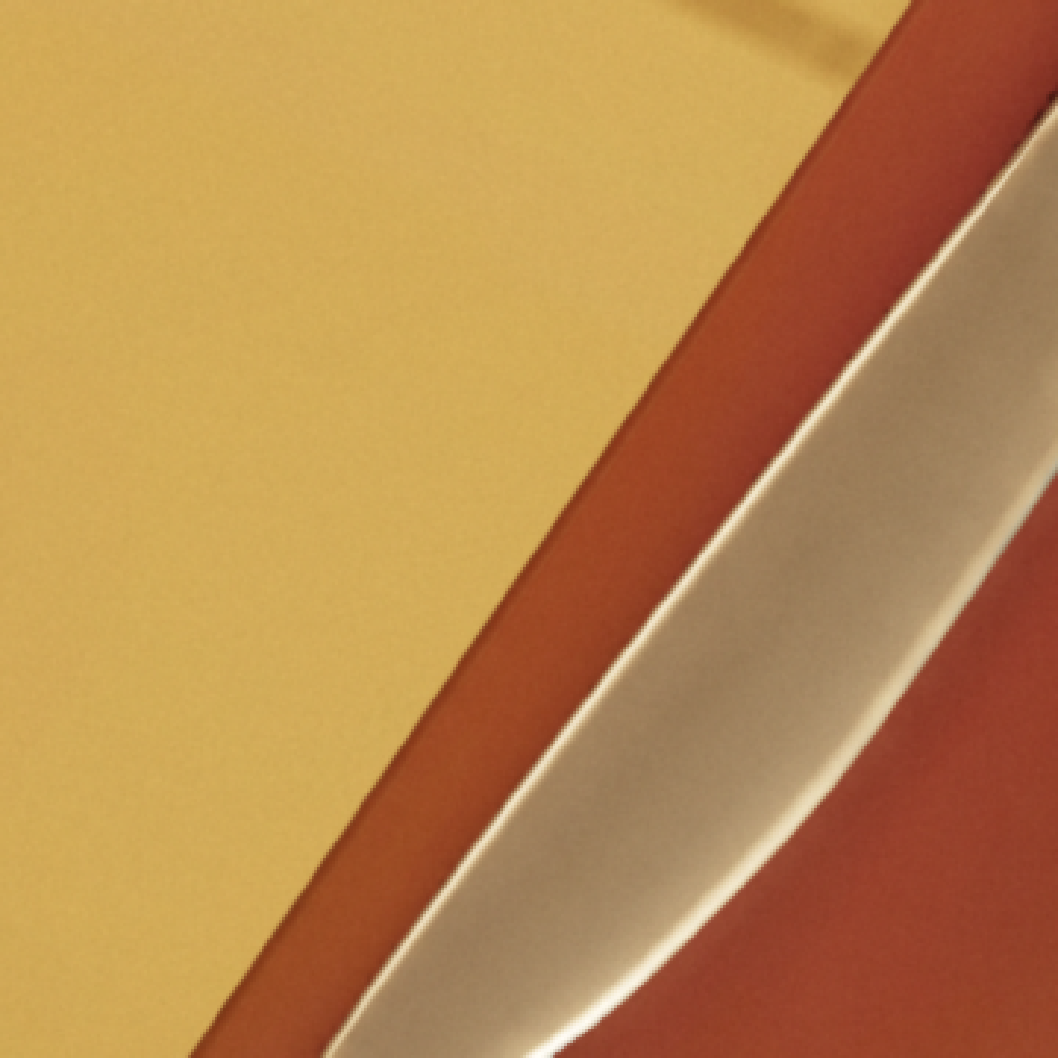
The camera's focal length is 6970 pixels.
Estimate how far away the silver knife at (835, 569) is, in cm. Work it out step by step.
Real size: about 2.0 cm
Opposite edges: (742, 497), (934, 646)
Size in pixels = sqrt((934 - 742)^2 + (646 - 497)^2) = 243 px
Distance = focal length * real size / size in pixels = 6970 * 2.0 / 243 = 57.4 cm
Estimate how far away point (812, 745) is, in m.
0.54
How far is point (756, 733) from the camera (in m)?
0.54
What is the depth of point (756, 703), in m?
0.54
